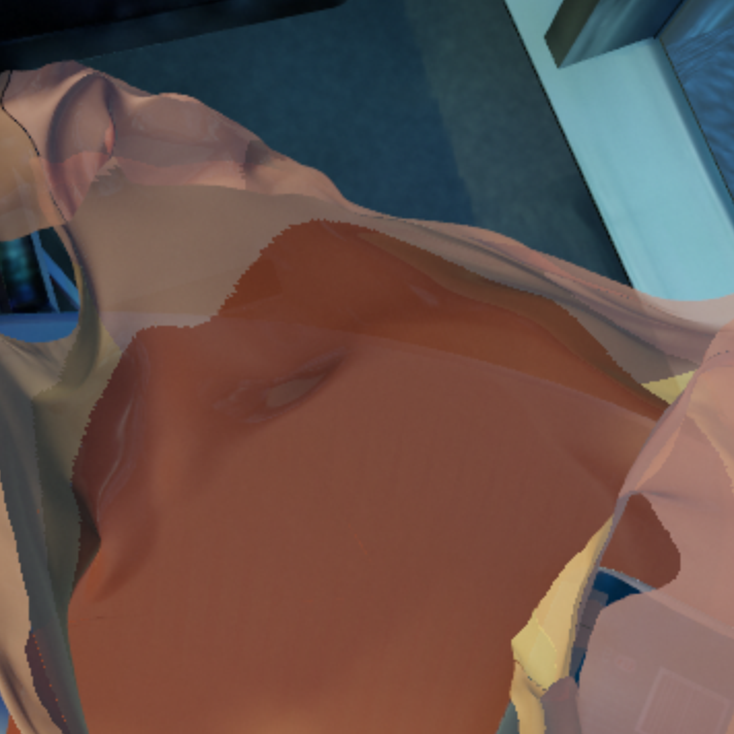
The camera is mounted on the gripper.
- distance from camera to the red plastic bag at (254,442) (m): 0.29
- the spot at (658,102) depth (from camera) (m): 1.49
- nearest to cam (the spot at (295,9)|the spot at (347,147)): spot at (295,9)
- depth to the spot at (339,137) (m): 1.44
- Euclidean the spot at (594,124)–the red plastic bag at (254,442) (m): 1.32
- the spot at (594,124) depth from viewpoint (m): 1.47
